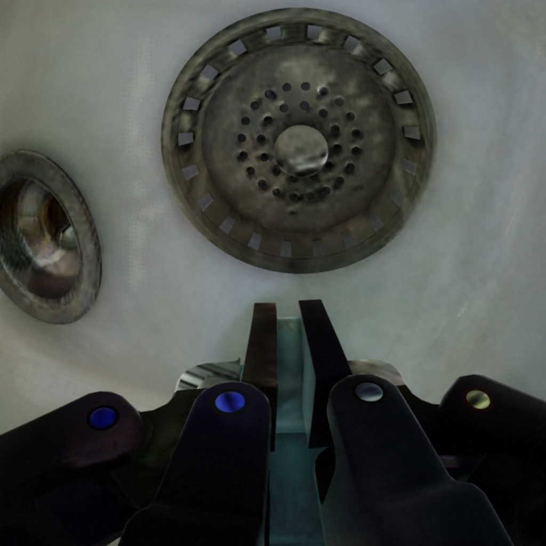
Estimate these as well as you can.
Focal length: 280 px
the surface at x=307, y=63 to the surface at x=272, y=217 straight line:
5.7cm
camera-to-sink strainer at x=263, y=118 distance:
8.2cm
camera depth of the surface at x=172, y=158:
7.6cm
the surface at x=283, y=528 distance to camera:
5.1cm
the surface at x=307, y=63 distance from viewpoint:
7.0cm
